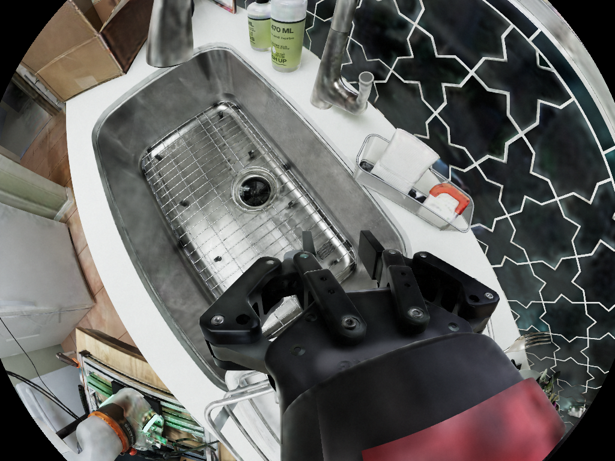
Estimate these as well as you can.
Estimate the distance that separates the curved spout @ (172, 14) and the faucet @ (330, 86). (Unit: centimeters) 28.9 cm
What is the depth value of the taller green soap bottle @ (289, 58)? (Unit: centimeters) 36.8 cm
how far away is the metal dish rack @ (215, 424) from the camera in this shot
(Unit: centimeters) 18.3 cm
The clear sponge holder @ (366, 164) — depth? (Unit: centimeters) 38.4 cm
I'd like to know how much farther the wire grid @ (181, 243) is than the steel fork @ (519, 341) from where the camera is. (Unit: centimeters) 34.1 cm
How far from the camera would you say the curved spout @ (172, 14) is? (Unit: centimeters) 9.2 cm
